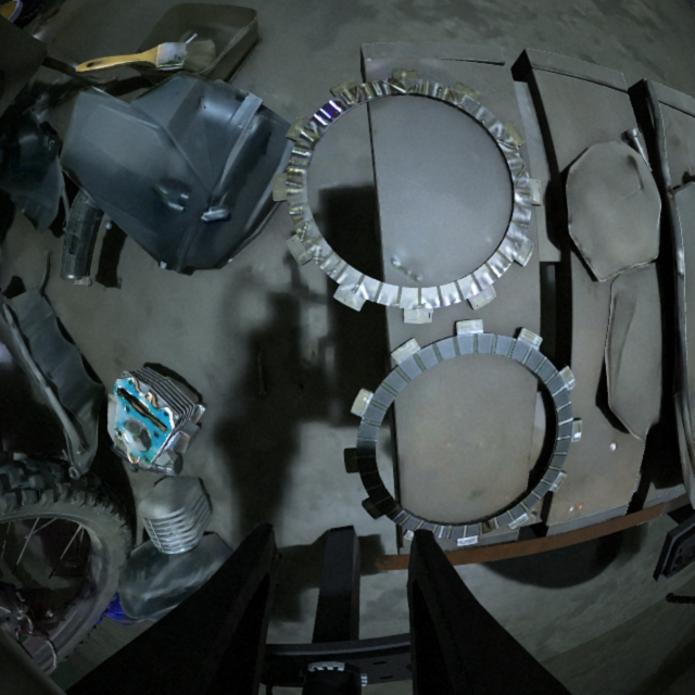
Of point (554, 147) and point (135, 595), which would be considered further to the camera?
point (135, 595)

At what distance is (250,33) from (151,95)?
259mm

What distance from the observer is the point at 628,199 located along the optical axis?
0.378ft

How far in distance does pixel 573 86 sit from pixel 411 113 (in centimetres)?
9.7

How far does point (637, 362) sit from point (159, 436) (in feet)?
1.579

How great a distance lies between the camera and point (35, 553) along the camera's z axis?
61.7cm

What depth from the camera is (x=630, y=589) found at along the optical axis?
0.552 metres

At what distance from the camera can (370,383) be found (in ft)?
1.587

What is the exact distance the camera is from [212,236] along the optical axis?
364 mm

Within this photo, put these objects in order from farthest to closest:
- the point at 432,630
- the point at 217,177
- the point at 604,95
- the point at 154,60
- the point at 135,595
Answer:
1. the point at 135,595
2. the point at 154,60
3. the point at 217,177
4. the point at 604,95
5. the point at 432,630

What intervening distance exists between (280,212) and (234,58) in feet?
0.876

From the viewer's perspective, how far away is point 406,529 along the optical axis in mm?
165

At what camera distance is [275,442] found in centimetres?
50.5

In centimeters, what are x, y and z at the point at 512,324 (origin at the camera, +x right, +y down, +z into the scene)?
(7.4, -1.1, 14.6)

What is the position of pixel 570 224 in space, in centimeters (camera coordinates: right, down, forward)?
(9.9, -5.4, 12.6)

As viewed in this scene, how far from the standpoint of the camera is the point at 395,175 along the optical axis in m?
0.138

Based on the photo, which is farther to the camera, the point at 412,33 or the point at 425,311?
the point at 412,33
